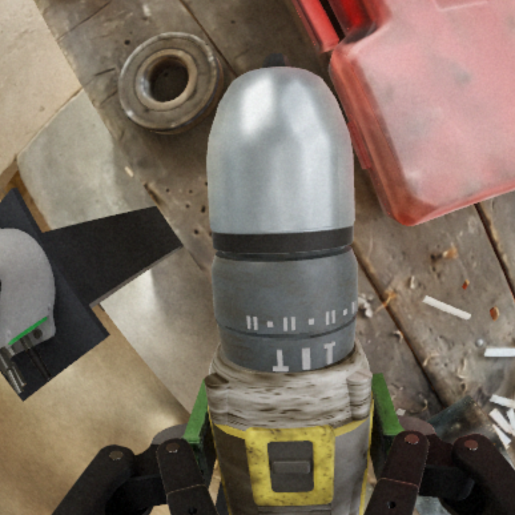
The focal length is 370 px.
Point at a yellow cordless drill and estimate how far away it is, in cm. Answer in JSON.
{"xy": [268, 397], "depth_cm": 9.3}
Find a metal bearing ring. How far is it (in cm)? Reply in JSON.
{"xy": [202, 101], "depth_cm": 32.9}
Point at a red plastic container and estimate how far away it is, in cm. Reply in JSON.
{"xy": [434, 55], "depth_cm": 26.3}
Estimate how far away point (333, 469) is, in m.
0.10
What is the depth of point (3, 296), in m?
0.32
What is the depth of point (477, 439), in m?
0.10
